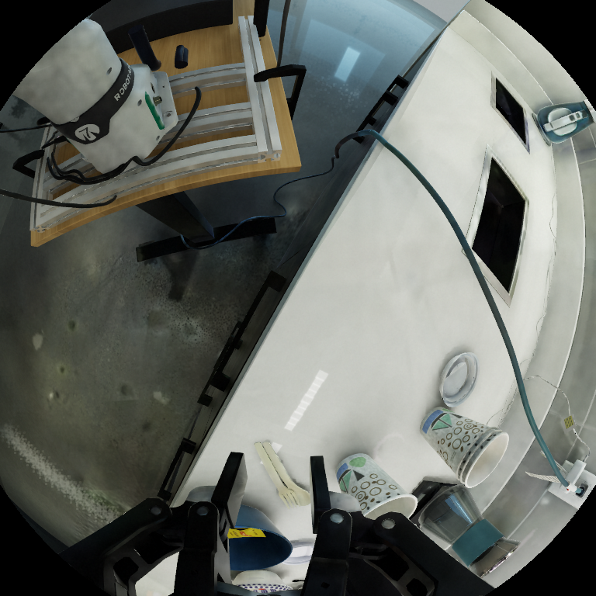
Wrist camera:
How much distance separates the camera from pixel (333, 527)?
about 5.7 centimeters
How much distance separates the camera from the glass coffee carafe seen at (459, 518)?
about 24.7 centimeters
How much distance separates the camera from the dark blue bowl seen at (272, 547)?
about 25.1 centimeters
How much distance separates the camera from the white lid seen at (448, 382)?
about 32.1 centimeters
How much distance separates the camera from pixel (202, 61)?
about 31.6 centimeters
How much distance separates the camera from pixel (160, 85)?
about 25.3 centimeters
